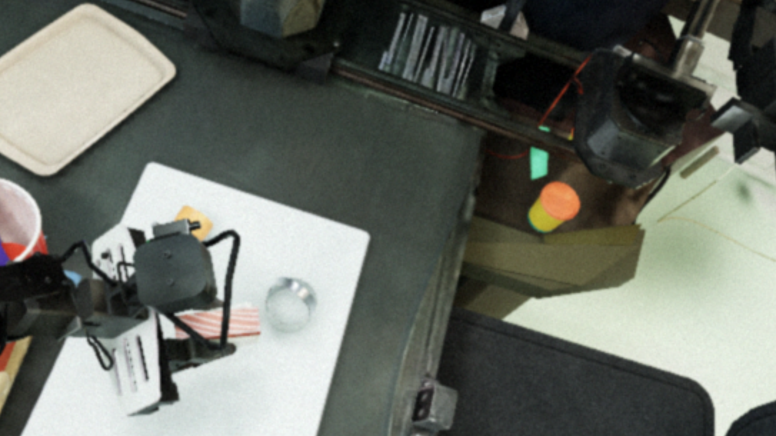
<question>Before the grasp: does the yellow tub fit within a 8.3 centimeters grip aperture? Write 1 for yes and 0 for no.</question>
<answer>1</answer>
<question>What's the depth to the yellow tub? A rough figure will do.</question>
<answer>98 centimeters</answer>
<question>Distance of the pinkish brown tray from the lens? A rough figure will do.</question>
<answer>74 centimeters</answer>
